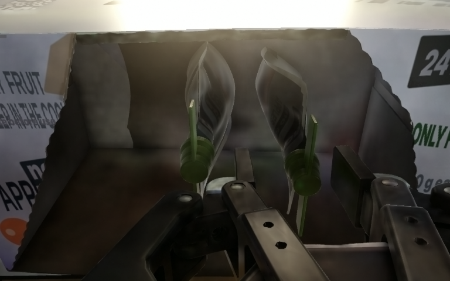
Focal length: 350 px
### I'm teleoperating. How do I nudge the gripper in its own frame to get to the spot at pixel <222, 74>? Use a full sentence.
The fingertips will meet the spot at pixel <222, 74> after a gripper-frame move of 0.034 m to the left, 0.030 m up and 0.075 m forward.

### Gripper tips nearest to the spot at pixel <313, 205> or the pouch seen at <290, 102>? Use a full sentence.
Comparing the spot at pixel <313, 205> with the pouch seen at <290, 102>, the fingertips are nearer to the pouch seen at <290, 102>.

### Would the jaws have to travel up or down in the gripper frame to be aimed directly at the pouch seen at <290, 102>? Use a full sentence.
For pointing at the pouch seen at <290, 102>, the required vertical shift in the gripper's own frame is up.

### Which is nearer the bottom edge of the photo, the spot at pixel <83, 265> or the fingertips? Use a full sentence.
The spot at pixel <83, 265> is closer to the bottom edge than the fingertips.

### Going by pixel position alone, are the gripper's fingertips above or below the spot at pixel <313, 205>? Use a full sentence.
The gripper's fingertips appear above the spot at pixel <313, 205> in the picture.

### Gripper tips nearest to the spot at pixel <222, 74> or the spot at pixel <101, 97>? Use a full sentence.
Comparing the spot at pixel <222, 74> with the spot at pixel <101, 97>, the fingertips are nearer to the spot at pixel <222, 74>.

